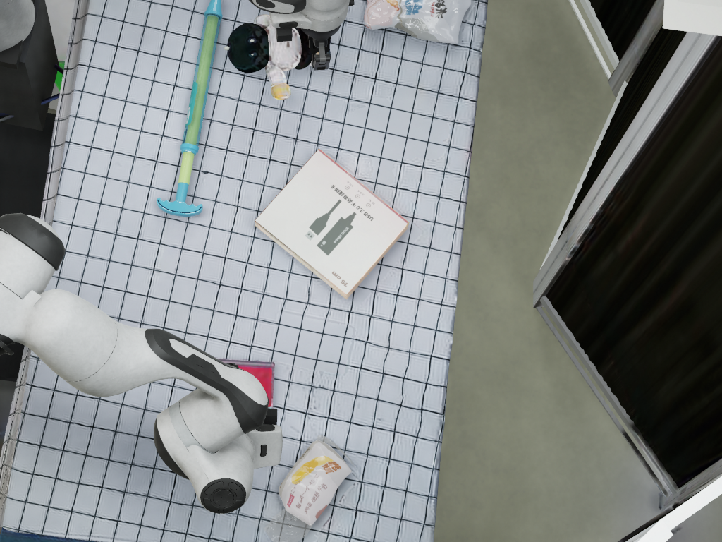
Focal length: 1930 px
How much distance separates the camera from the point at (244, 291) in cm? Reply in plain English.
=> Roughly 332cm from the viewpoint.
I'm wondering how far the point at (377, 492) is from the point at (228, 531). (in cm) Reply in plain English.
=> The distance is about 26cm.
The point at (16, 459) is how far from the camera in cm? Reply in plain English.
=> About 322cm from the camera.
